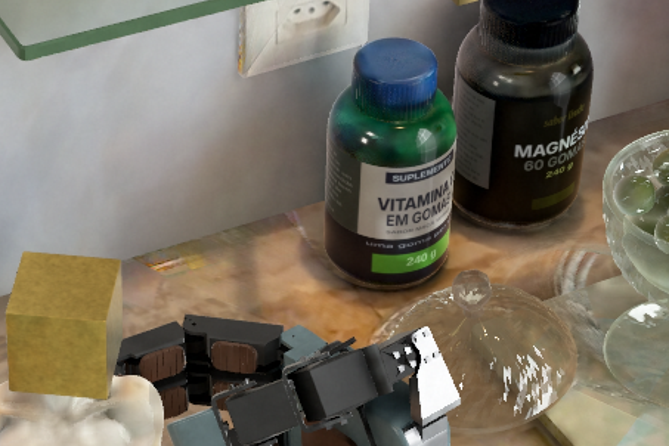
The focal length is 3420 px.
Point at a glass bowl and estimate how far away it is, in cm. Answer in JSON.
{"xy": [656, 340], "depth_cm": 187.2}
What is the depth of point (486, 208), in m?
1.978
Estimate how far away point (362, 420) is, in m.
1.669
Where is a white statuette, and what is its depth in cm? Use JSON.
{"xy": [62, 434], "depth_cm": 155.5}
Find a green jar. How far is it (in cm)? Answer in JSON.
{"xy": [406, 167], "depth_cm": 188.9}
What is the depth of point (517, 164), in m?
1.951
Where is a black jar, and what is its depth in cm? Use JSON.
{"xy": [532, 186], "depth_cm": 196.2}
